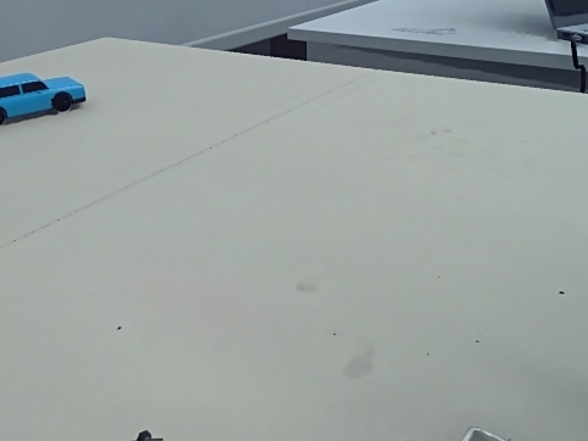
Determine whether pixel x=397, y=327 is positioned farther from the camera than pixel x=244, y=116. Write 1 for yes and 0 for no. 0
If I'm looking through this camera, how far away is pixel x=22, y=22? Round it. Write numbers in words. Eighty-five centimetres
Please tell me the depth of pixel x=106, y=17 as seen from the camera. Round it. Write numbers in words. Ninety-six centimetres
